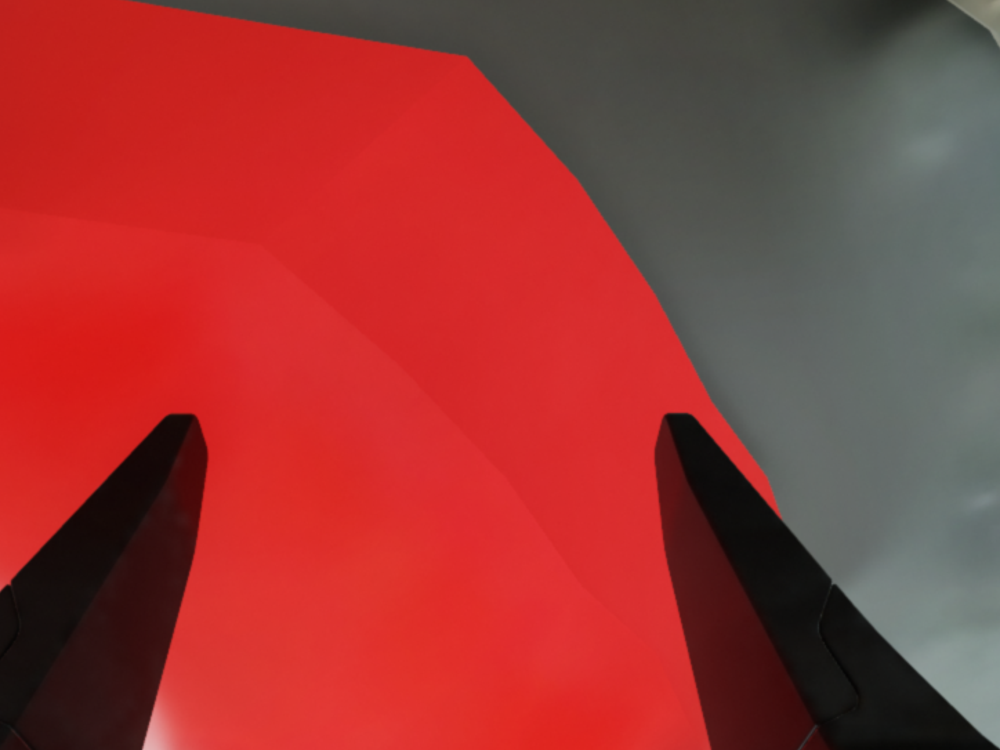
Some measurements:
Say how far the tool tip is from pixel (434,419). (in mm) approx. 26 millimetres
If we only count the gripper's forward direction, how far is pixel (183,370) from the fingertips (mm)? approx. 14 millimetres
so is pixel (183,370) left of the tool tip or what yes
